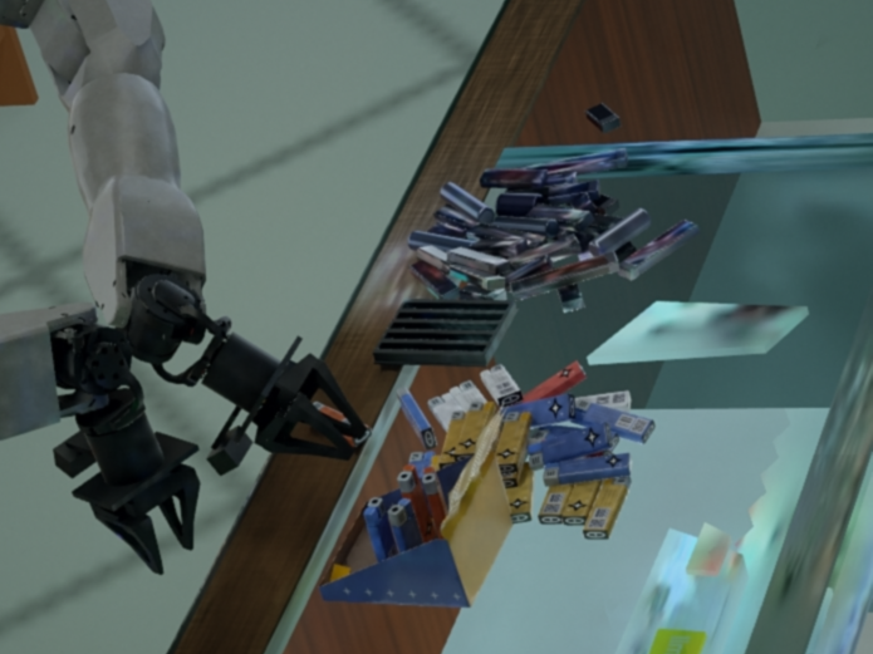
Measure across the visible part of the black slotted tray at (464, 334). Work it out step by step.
Physical span ≈ 12.5 cm
Edges: (385, 331), (504, 334)
Apparent span = √((504 − 385)² + (334 − 331)²) = 119 px
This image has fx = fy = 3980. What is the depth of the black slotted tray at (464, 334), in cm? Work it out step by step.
Distance = focal length × physical span / apparent span = 3980 × 12.5 / 119 = 418.1 cm
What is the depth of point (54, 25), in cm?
399.8
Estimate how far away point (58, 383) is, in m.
3.51
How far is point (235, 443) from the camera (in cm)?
375.2
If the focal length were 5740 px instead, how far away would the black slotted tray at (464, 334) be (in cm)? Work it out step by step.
Distance = focal length × physical span / apparent span = 5740 × 12.5 / 119 = 602.9 cm
